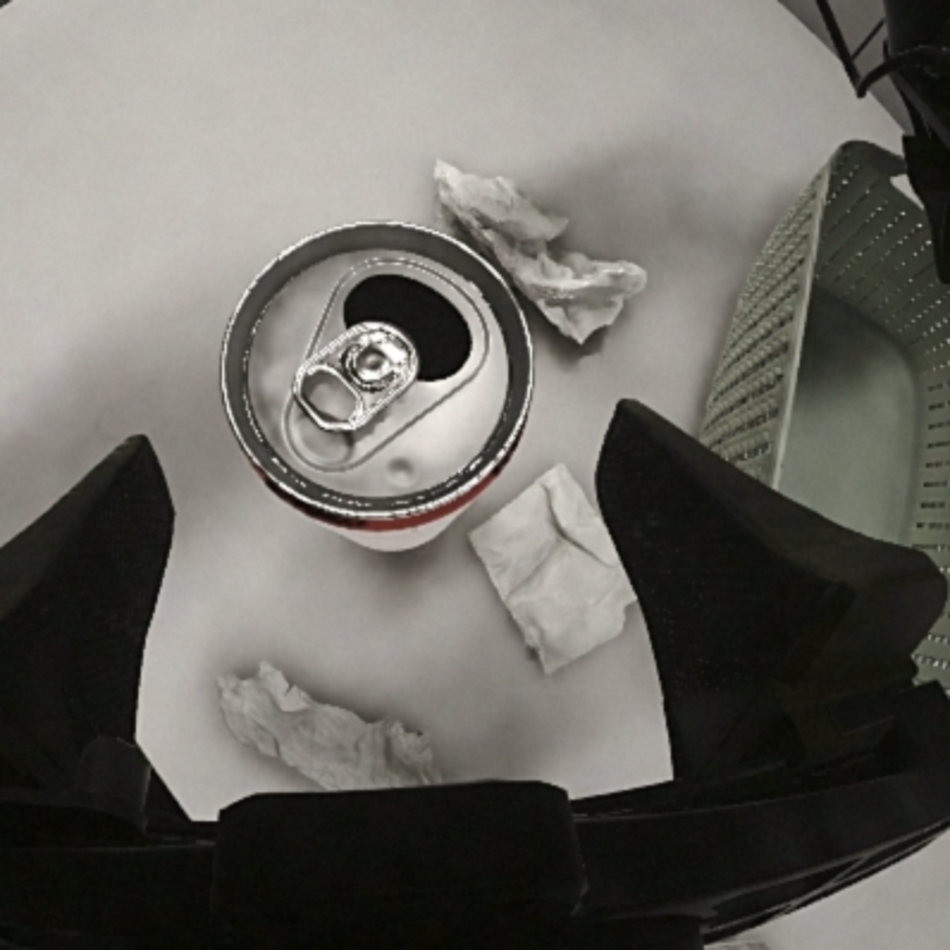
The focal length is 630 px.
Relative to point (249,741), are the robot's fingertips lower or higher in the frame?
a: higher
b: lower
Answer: a
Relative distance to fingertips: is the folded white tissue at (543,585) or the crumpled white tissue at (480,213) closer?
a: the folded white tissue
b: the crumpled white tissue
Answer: a
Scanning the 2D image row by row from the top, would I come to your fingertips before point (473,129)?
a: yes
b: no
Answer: b
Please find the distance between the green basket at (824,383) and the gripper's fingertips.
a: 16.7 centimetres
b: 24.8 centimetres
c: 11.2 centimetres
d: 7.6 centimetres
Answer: b
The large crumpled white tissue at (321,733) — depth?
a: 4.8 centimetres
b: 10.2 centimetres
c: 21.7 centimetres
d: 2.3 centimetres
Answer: c
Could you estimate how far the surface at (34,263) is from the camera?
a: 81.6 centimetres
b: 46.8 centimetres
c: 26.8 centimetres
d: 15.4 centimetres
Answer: c
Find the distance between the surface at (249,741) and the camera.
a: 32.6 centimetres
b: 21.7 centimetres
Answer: b
